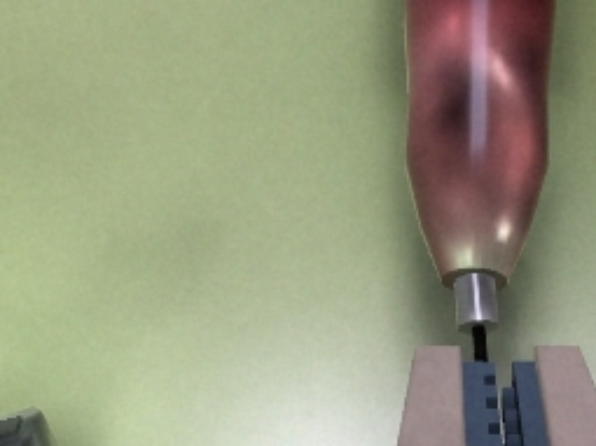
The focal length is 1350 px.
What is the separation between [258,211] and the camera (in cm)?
17.4

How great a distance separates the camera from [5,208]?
0.18 m

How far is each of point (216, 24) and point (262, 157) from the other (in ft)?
0.08

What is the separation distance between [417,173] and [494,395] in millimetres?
33

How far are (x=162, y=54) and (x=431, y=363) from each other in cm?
8.3

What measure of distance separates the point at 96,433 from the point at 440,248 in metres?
0.05

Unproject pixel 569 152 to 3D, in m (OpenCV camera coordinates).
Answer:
(0.035, -0.009, 0.174)

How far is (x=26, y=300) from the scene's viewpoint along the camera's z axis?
6.69 inches

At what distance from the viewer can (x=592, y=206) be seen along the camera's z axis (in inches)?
6.68

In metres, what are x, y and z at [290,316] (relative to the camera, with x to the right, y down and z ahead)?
(-0.001, 0.011, 0.165)

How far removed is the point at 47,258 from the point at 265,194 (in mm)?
28

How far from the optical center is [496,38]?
0.470ft

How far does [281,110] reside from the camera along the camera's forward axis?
182 mm

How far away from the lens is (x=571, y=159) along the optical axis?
0.17m

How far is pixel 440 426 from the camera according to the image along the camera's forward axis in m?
0.11

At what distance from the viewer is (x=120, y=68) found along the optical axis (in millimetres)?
188

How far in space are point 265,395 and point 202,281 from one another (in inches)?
0.70

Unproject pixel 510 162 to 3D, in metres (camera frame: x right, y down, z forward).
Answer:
(0.022, -0.006, 0.138)
